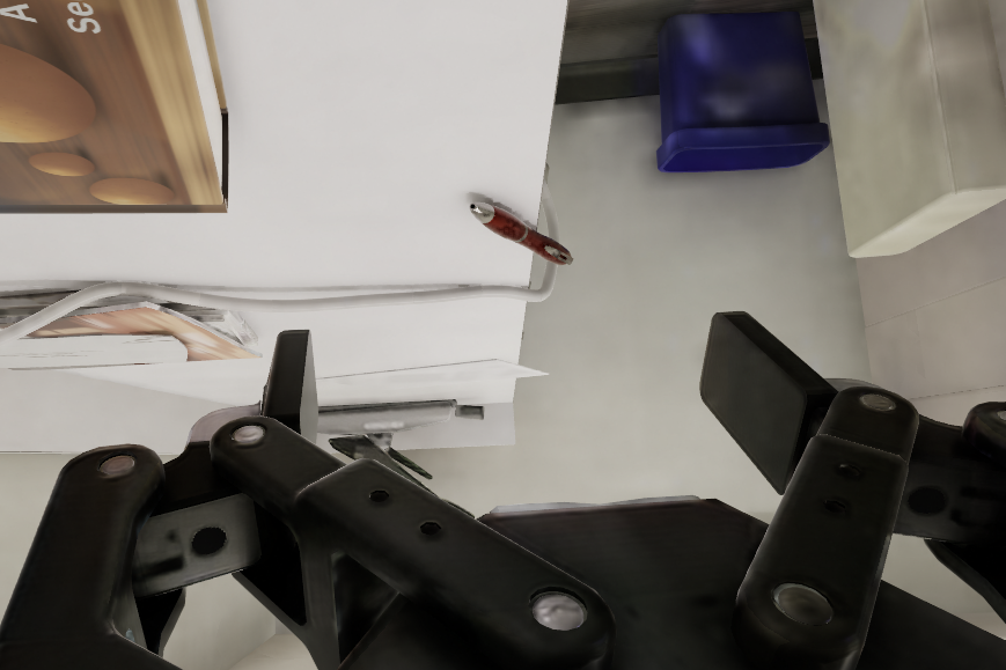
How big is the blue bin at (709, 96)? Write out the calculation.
True size ≈ 35.7 cm
Edges: (740, 12), (743, 169)
Apparent size = √((743 - 740)² + (169 - 12)²) = 157 px
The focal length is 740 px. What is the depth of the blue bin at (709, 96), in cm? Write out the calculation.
Depth = focal length × true size / apparent size = 740 × 35.7 / 157 = 168.3 cm
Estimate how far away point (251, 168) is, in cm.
32.9
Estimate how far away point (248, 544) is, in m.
0.115
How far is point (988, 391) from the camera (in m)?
1.226
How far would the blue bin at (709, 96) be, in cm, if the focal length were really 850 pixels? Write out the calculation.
Depth = focal length × true size / apparent size = 850 × 35.7 / 157 = 193.3 cm
